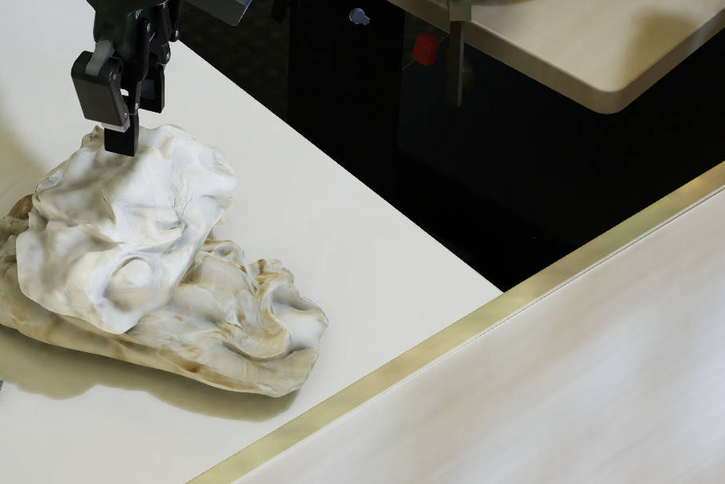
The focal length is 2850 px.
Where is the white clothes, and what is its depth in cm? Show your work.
Position in the image: (87, 241)
Edge pixels: (51, 169), (187, 270)
Size in pixels = sqrt((187 - 51)^2 + (270 - 169)^2) = 169 px
True size: about 12.0 cm
Depth = focal length * true size / size in pixels = 2850 * 12.0 / 169 = 202.4 cm
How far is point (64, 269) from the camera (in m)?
1.88
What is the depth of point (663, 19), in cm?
230.5
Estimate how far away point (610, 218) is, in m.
2.94
